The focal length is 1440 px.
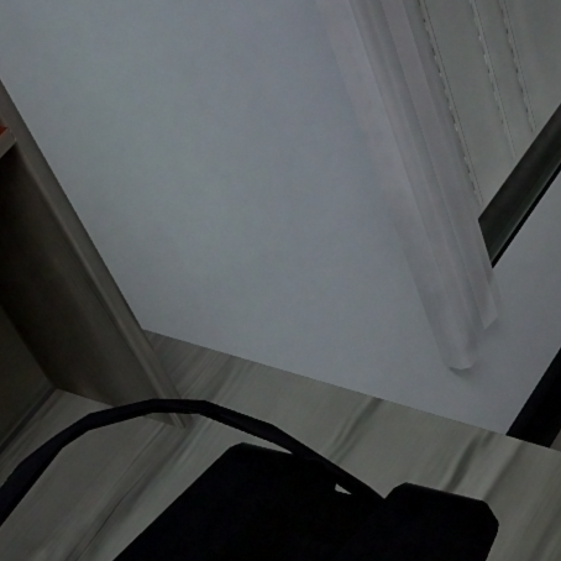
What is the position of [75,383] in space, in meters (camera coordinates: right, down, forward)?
(-0.152, 0.077, 1.065)

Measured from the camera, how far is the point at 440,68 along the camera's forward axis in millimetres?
1525

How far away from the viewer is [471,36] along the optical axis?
5.134 ft

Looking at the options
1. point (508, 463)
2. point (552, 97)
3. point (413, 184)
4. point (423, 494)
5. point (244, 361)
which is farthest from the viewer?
point (552, 97)

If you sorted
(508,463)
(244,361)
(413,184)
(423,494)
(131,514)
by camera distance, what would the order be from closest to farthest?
1. (423,494)
2. (508,463)
3. (131,514)
4. (244,361)
5. (413,184)

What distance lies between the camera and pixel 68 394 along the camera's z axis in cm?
108.6

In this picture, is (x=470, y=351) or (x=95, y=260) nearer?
(x=95, y=260)

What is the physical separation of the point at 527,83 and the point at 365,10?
17.11 inches

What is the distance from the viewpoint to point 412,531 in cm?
42.8

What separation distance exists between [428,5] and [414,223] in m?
0.23

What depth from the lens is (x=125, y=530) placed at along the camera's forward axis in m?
0.97

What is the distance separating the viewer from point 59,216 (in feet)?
2.90

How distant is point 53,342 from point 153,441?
10.2 cm

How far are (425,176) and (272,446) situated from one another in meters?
0.55

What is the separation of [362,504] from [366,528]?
46mm

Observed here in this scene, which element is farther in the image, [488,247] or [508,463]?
[488,247]

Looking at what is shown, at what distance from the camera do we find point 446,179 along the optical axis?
149.5 centimetres

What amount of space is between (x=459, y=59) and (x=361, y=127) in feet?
0.72

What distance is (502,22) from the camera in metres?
1.61

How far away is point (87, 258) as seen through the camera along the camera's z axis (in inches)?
35.76

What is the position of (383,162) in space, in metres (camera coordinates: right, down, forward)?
(0.100, -0.115, 1.408)

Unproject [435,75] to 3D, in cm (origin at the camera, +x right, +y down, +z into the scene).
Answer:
(16.3, -21.5, 152.4)

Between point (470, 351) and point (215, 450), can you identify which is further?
point (470, 351)
